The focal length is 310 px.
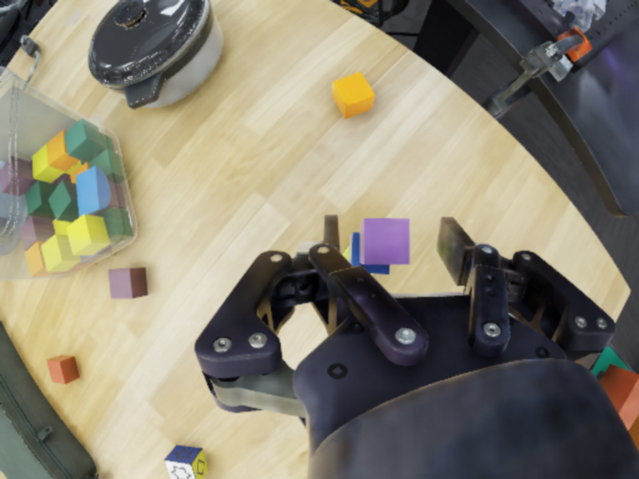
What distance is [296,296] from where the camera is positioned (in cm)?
12.6

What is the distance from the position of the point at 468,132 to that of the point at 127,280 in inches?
12.51

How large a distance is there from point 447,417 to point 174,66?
0.881ft

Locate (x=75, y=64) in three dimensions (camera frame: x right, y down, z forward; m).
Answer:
(-0.309, -0.222, 0.267)

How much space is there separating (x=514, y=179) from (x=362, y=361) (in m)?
0.249

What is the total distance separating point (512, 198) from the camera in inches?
9.48

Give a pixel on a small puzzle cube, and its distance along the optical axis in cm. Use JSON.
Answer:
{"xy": [179, 457], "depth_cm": 21.9}

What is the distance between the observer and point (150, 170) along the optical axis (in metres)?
0.254

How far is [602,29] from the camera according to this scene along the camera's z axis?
18.4 centimetres

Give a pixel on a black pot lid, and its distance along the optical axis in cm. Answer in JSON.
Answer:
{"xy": [137, 45], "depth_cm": 18.4}

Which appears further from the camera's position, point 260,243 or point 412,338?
point 260,243

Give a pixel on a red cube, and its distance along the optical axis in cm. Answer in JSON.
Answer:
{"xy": [69, 372], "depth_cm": 23.3}

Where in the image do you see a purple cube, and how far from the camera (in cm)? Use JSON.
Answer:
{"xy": [381, 243], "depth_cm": 16.7}

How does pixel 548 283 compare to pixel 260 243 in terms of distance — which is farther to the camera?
pixel 260 243

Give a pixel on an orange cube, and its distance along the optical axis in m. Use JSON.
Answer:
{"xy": [353, 101], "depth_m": 0.223}

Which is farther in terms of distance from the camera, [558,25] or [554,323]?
[558,25]

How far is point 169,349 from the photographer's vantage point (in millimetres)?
246

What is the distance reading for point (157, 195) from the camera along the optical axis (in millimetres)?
252

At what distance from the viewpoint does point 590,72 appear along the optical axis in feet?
0.655

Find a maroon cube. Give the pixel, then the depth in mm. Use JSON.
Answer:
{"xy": [135, 283], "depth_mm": 230}

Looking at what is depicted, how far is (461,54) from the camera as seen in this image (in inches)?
15.26

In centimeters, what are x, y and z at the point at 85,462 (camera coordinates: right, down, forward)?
(-27.5, 26.2, 22.7)
